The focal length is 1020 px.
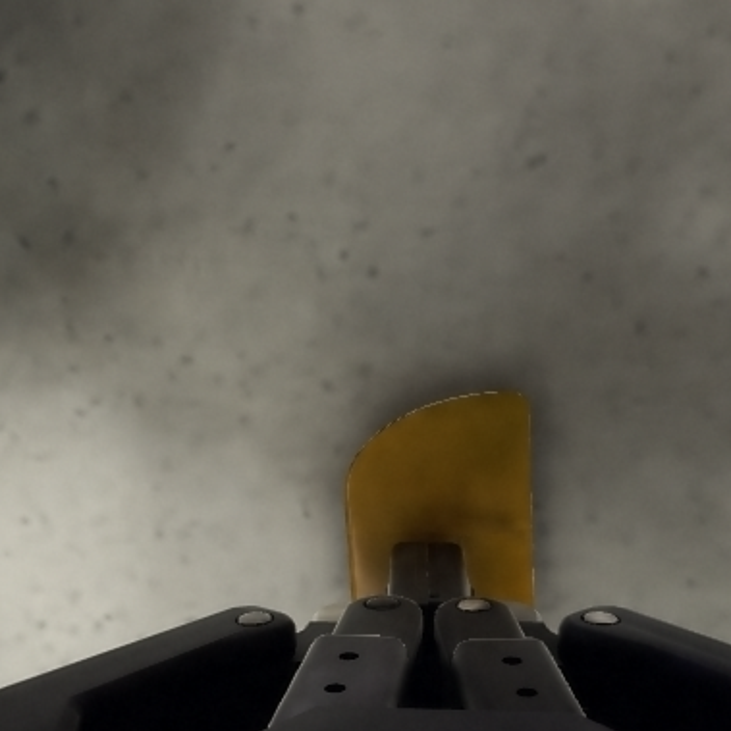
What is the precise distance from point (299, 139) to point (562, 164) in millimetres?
52

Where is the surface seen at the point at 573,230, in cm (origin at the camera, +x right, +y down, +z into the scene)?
(4.1, -2.7, 19.9)

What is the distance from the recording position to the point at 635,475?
0.666 feet

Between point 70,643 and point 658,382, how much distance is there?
0.13 meters

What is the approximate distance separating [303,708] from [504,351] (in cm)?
10.6

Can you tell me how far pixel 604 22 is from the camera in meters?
0.20

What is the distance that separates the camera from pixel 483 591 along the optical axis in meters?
0.20

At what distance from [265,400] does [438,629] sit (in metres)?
0.07

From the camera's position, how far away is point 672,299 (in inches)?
7.84

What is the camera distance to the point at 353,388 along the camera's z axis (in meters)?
0.20

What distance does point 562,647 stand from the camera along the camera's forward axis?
145 millimetres

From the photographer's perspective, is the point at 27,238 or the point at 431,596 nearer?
the point at 431,596

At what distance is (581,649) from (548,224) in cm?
8.9

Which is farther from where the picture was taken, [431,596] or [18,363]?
[18,363]

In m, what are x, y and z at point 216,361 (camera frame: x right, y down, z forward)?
(-0.029, -0.001, 0.205)

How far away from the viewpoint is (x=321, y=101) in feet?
0.65

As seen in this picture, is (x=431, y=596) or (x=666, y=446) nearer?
(x=431, y=596)

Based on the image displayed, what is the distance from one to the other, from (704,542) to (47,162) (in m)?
0.15

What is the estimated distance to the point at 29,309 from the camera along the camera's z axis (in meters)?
0.21

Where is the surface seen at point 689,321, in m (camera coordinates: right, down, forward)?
(0.065, -0.009, 0.199)

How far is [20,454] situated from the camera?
8.23 inches
